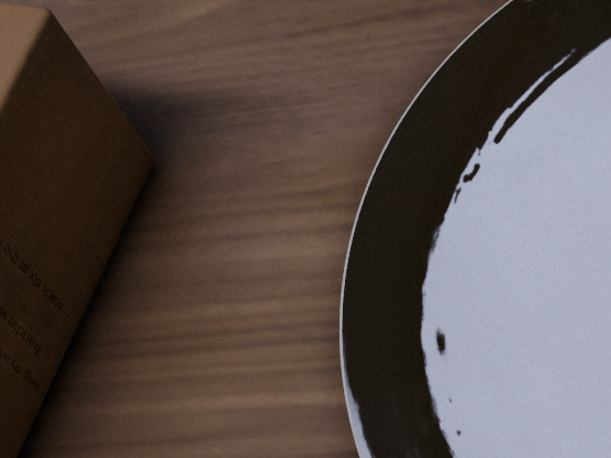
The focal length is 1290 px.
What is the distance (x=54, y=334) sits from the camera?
0.398 m

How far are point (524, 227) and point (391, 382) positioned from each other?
0.063 meters

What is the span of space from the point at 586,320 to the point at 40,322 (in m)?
0.160

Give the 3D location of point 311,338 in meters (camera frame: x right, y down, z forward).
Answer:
(0.002, 0.033, 0.391)

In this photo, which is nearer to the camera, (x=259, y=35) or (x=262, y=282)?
(x=262, y=282)

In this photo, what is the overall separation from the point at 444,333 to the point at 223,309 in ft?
0.238

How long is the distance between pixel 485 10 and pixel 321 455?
0.158 meters

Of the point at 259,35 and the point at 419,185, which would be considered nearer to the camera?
the point at 419,185

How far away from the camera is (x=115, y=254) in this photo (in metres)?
0.423

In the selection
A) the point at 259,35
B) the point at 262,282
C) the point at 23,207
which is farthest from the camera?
the point at 259,35

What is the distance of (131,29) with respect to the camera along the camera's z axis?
1.527 feet

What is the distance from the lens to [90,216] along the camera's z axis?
0.403m

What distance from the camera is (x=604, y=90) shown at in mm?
397

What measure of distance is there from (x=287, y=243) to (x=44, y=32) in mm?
101

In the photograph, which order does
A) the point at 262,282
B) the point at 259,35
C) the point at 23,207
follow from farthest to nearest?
the point at 259,35 → the point at 262,282 → the point at 23,207

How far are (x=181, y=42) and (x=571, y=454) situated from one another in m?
0.202

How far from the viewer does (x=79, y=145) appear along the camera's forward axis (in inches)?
15.31

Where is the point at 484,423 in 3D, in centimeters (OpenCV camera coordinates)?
(5.0, 5.4, 35.9)

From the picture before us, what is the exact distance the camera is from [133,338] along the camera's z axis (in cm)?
40.7

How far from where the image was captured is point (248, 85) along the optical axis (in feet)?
1.444

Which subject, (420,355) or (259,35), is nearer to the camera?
(420,355)

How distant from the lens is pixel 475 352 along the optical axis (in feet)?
1.211

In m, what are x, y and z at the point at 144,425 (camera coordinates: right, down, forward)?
(-0.048, 0.059, 0.393)
